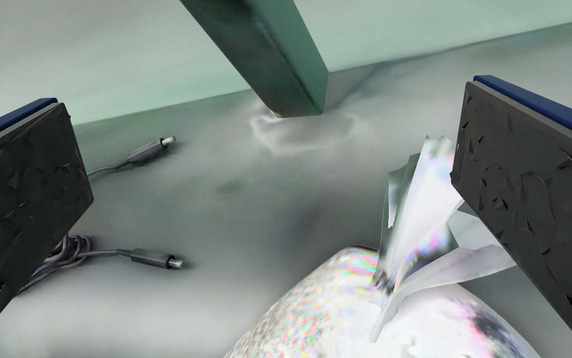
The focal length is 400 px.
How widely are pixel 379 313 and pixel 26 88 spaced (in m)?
0.530

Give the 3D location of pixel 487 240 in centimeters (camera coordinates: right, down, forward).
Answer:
(9.0, 2.7, 17.6)

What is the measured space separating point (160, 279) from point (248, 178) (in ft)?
0.334

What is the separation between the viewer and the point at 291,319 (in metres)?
0.202

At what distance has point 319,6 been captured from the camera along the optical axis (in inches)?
14.13

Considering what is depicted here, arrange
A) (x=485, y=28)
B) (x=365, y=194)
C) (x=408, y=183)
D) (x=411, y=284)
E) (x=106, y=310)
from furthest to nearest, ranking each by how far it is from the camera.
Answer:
(x=106, y=310) > (x=485, y=28) > (x=365, y=194) > (x=408, y=183) > (x=411, y=284)

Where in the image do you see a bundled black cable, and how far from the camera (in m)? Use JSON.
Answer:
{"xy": [137, 254], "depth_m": 0.299}

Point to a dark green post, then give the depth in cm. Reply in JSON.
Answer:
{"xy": [296, 68], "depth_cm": 25.1}

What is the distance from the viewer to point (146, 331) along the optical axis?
0.949 ft

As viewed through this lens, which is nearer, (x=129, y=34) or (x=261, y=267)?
(x=261, y=267)

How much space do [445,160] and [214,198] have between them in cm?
19.3

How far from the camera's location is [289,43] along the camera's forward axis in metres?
0.240

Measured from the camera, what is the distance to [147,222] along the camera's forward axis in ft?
1.071

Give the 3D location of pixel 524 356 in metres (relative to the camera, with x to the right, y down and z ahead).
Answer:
(0.095, 0.071, 0.158)

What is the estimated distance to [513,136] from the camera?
6.9 cm

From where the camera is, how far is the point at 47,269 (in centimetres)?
35.3

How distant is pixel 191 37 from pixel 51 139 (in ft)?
1.199

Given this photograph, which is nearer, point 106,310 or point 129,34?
point 106,310

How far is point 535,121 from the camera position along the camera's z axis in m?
0.062
